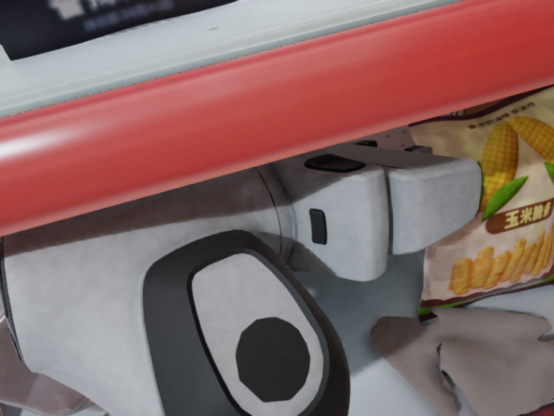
(1) how much farther is the grey cloth located at (x=475, y=362) compared to the point at (x=227, y=303)
[cm]
Solution: Approximately 24 centimeters.
(2) How far is the point at (x=175, y=323) from me, looking through this camera? [cm]
Solution: Maybe 15 centimeters.
(3) Estimate the distance that separates the grey cloth located at (x=475, y=362) and the point at (x=175, y=323). [cm]
Solution: That's roughly 37 centimeters.
